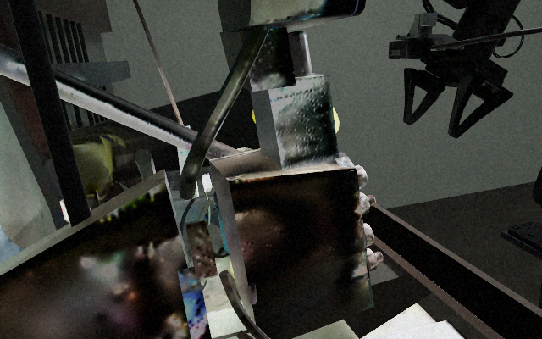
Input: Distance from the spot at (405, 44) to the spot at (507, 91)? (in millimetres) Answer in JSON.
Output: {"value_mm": 135}
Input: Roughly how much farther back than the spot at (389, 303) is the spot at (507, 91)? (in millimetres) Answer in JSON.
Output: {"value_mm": 202}
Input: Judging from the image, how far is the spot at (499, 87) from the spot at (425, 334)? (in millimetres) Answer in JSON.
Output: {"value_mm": 299}
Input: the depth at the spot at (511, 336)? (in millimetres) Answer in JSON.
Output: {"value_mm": 183}
